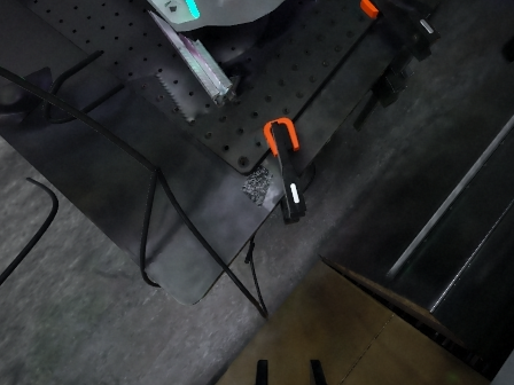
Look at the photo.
right of the claw: the black appliance at (x=503, y=202)? Answer yes or no.

Yes.

Please say if pixel (x=420, y=250) is on the left or right of the tool.

right

To get my fingers lined up with pixel (x=272, y=377), which way and how far do I move sideways? Give it in centimeters.

left by 1.2

How far is the black appliance at (x=503, y=202) beyond where the jaws currently end, along the gripper axis? Give it in centimeters.

4.2

how far is pixel (x=272, y=377) in front of gripper along the direction its pointing
Give it in centimeters.

32.7

